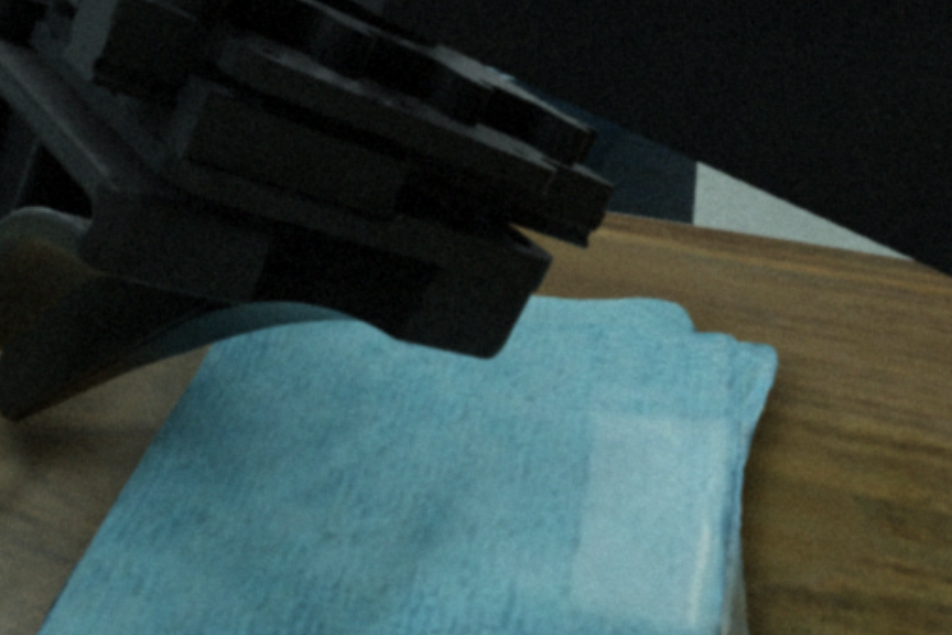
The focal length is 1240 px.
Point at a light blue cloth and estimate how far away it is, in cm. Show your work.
Position in the image: (432, 511)
Endpoints: (132, 473), (743, 570)
Size in pixels = sqrt((743 - 132)^2 + (570 - 473)^2) = 619 px
True size ≈ 10.8 cm
Depth = focal length * true size / size in pixels = 1240 * 10.8 / 619 = 21.6 cm
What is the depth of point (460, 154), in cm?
15.3
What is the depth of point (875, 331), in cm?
25.7
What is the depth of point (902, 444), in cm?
23.0
